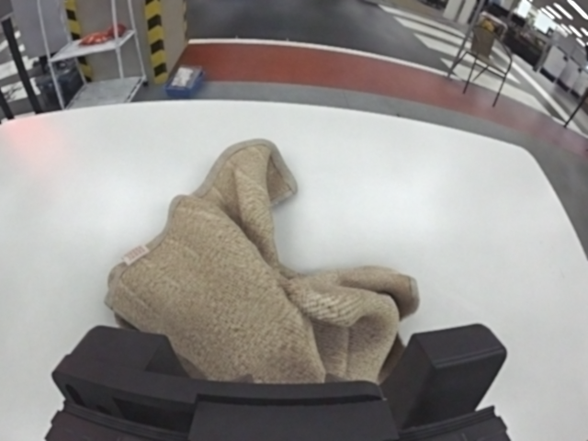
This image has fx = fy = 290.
Nearer to the end effector: the point at (296, 105) or the point at (201, 280)? point at (201, 280)
How far must you still advance to be level with the point at (130, 245) in centimeters? Digits only. 13.7
Lining up with the point at (130, 245) — what's the left/right and up/down move for the gripper in centimeters? left: 16.5, then up: 2.2
